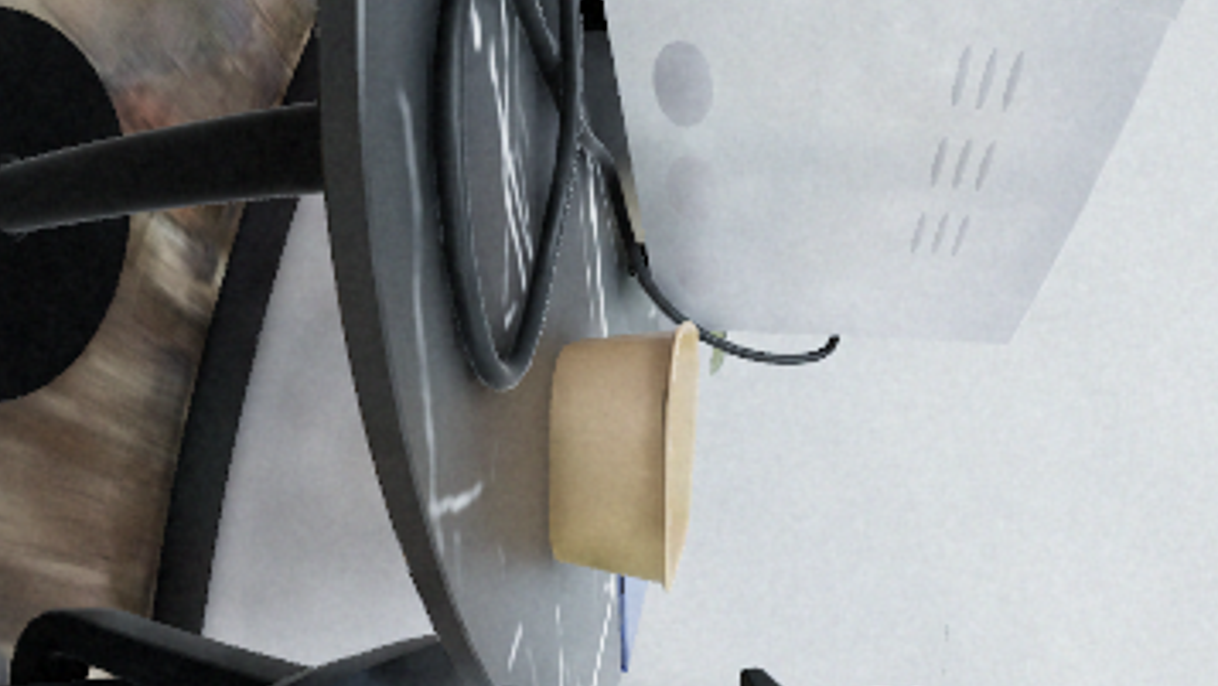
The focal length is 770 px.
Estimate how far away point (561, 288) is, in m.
0.315
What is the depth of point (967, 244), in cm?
38.7
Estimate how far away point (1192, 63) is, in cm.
100.1
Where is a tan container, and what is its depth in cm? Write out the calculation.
Location: (639, 489)
Edges: (624, 334), (624, 576)
Apparent size = 576 - 334 = 242 px
Actual size ≈ 10.0 cm
Distance from the camera = focal length × actual size / apparent size = 770 × 10.0 / 242 = 31.8 cm
